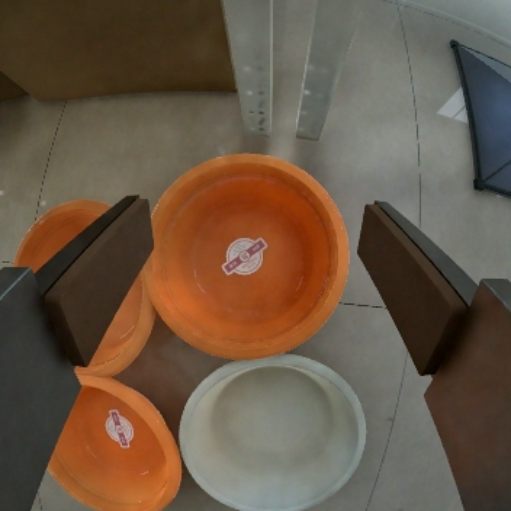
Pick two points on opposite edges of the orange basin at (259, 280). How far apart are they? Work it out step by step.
Physical size ≈ 29.6 cm
Edge pixels: (233, 359), (262, 155)
Size in pixels = √((262 - 233)² + (359 - 155)²) = 206 px
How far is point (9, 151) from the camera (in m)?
0.606
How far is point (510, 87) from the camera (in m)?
0.478
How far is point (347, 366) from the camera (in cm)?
54.0
